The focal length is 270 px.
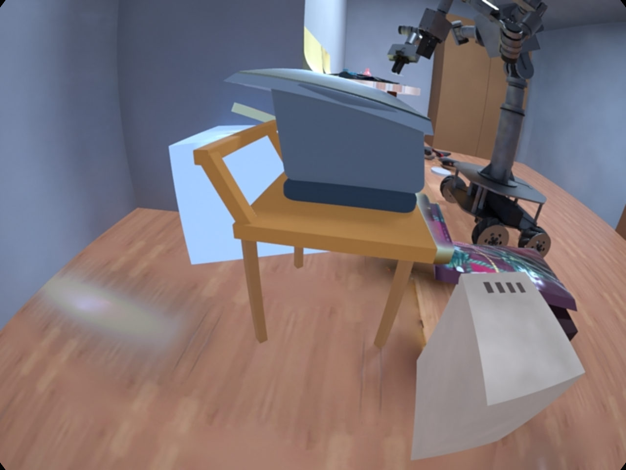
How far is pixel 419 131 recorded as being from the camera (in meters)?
0.527

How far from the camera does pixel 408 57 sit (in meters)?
0.945

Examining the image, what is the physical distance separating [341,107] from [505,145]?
1.079m

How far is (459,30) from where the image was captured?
3.593ft

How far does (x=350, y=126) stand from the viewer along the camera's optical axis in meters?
0.540

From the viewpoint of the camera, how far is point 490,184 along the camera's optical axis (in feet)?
3.559

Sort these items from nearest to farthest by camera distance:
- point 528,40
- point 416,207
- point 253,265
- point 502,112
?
point 253,265, point 416,207, point 528,40, point 502,112

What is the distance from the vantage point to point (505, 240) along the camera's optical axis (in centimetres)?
101.5

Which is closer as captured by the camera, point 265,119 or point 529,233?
point 265,119

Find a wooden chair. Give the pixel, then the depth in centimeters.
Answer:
(343, 225), 51.5 centimeters

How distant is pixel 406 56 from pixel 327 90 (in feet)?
2.382

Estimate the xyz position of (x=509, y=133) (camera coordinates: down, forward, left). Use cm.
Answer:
(-51.0, 102.2, -99.3)

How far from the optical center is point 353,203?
0.576 meters

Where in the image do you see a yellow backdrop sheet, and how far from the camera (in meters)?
(309, 41), 0.958 meters

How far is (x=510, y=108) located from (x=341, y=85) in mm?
1025

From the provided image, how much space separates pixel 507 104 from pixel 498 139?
197 mm

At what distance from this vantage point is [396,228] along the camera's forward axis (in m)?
0.513

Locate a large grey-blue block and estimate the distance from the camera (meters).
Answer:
(333,131), 0.549 meters

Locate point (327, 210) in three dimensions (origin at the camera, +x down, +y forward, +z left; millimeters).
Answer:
(-53, 570, -32)

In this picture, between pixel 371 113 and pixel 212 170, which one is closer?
pixel 212 170
